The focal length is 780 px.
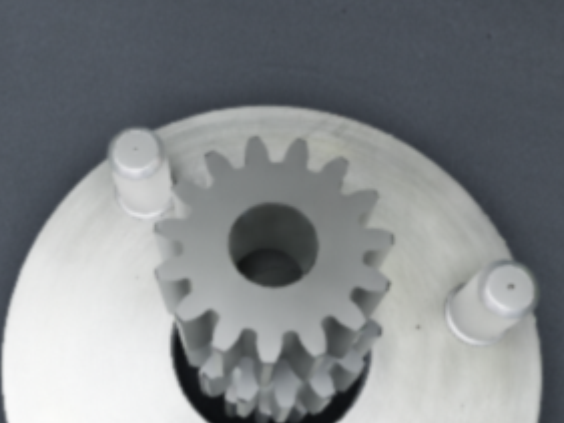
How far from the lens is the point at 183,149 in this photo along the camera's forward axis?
217mm

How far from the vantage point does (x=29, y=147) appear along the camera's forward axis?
0.732 ft

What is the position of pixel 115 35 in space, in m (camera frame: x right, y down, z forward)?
(-0.051, -0.054, 0.239)

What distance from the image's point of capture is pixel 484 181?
22.8cm

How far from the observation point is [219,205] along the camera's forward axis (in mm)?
138

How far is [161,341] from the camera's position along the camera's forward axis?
7.75 inches

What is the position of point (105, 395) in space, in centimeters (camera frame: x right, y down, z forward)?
(-4.4, 4.6, 19.1)

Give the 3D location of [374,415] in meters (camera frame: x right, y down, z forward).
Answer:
(0.023, 0.051, 0.193)

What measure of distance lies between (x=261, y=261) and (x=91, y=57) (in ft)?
0.353

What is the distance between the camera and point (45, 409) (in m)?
0.189

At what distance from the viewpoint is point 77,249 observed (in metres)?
0.204

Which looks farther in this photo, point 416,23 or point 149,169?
point 416,23

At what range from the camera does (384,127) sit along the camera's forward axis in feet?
0.762

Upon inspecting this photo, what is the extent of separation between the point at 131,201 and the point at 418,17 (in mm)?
110

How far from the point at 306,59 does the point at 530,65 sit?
0.068 meters

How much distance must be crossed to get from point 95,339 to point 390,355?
0.075 meters

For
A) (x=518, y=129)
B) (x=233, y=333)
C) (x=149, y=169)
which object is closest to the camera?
(x=233, y=333)

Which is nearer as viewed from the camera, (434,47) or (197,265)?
(197,265)

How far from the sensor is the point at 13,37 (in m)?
0.236

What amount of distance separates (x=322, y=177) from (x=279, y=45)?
109mm

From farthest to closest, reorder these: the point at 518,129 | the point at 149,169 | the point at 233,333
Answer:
the point at 518,129 > the point at 149,169 > the point at 233,333

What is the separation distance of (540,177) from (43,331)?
0.145 metres

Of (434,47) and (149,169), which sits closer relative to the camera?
(149,169)
